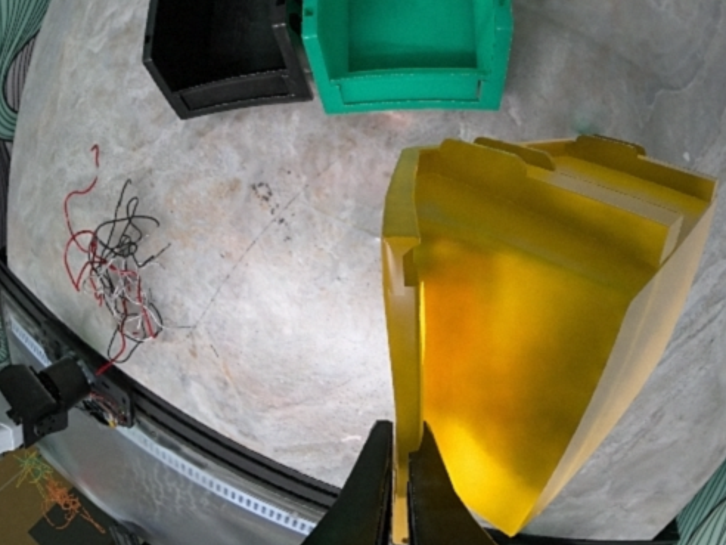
**Question:** How far is the black bin at <245, 33> from where the fingertips are (cm)? Roughly is fine. Tell me briefly.
**Answer:** About 31 centimetres straight-line.

